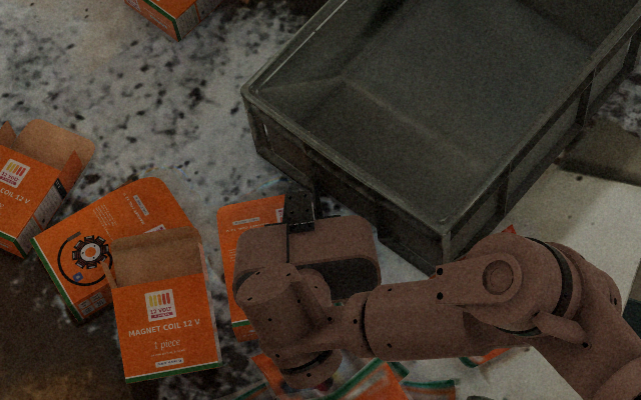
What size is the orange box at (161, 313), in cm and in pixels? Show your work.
Physical span ≈ 16.6 cm
Opposite edges: (147, 233), (173, 375)
Span in the image = √((173 − 147)² + (375 − 233)²) = 144 px
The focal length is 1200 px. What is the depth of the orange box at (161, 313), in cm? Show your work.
Depth = focal length × physical span ÷ span in the image = 1200 × 16.6 ÷ 144 = 138.3 cm
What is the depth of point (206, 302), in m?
1.332
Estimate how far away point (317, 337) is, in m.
1.046
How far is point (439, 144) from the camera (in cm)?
147.9
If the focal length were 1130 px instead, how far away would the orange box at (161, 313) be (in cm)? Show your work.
Depth = focal length × physical span ÷ span in the image = 1130 × 16.6 ÷ 144 = 130.3 cm
